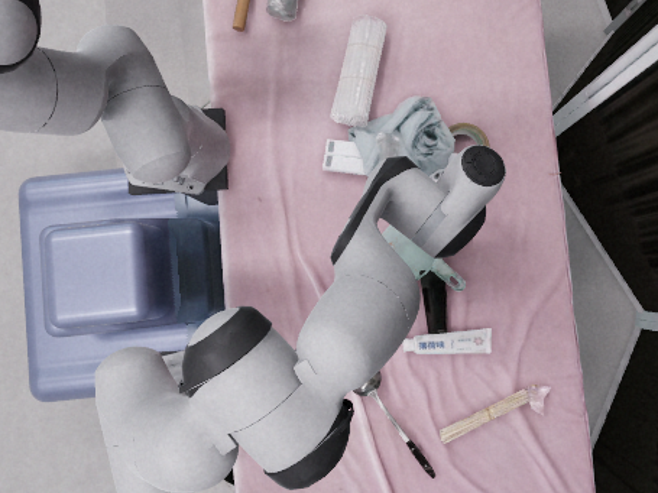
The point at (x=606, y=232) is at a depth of 1.82 m.
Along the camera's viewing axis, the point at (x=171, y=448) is 0.66 m out.
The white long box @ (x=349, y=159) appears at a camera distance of 1.26 m.
